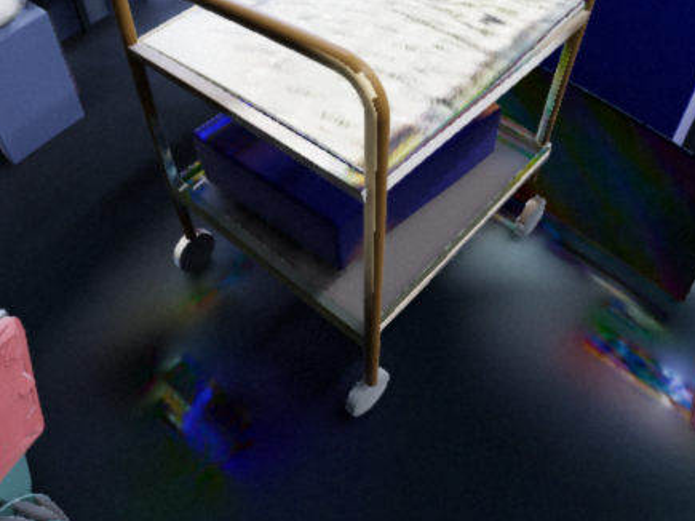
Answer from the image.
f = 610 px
Input: Is it the gold-brown framed cart at (331, 61) or point (98, 517) that's closer to the camera? Reply in plain English.
Output: In the comparison between the gold-brown framed cart at (331, 61) and point (98, 517), the closer to the camera is the gold-brown framed cart at (331, 61).
Input: Work out how far point (687, 363) is from the camera's viewpoint. Reply in plain English.
Output: Judging by eye, point (687, 363) is 101.1 cm from the camera.
Input: Which is nearest the camera out of point (339, 154) and point (630, 312)? Reply in plain English.
Output: When point (339, 154) and point (630, 312) are compared by distance to the camera, the closer is point (339, 154).
